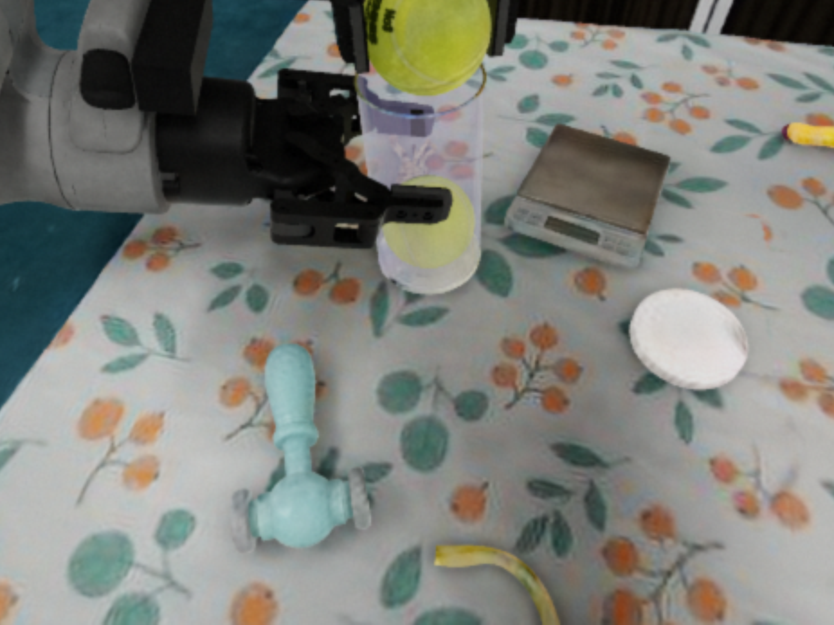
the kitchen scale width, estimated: 10 cm
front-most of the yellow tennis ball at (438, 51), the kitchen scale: the yellow tennis ball
